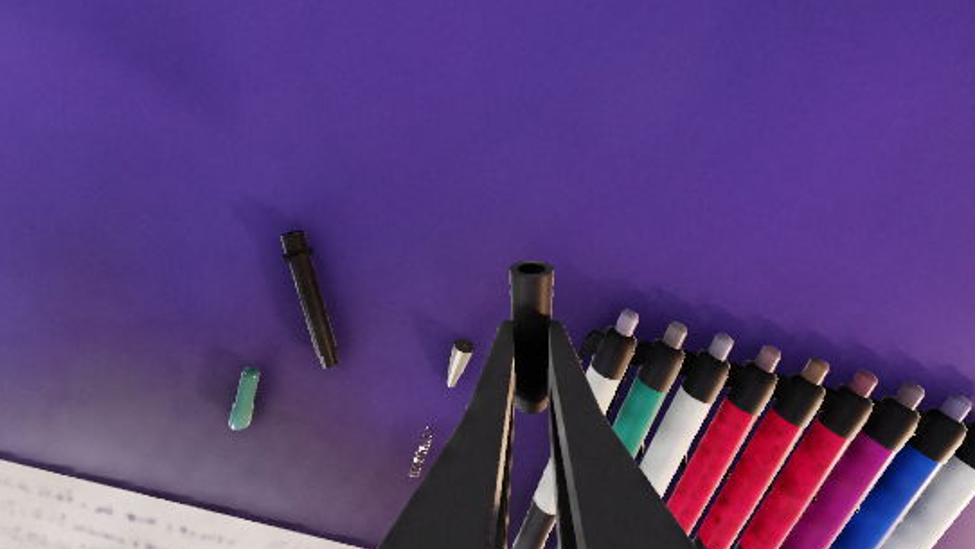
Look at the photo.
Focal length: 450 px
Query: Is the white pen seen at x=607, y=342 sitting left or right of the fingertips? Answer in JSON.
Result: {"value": "right"}
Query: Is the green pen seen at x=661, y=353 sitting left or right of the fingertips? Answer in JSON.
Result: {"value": "right"}
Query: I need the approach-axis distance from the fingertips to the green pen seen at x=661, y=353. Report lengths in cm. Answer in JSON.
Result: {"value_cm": 1.6}
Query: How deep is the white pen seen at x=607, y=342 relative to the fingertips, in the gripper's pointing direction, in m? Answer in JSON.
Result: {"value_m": 0.019}
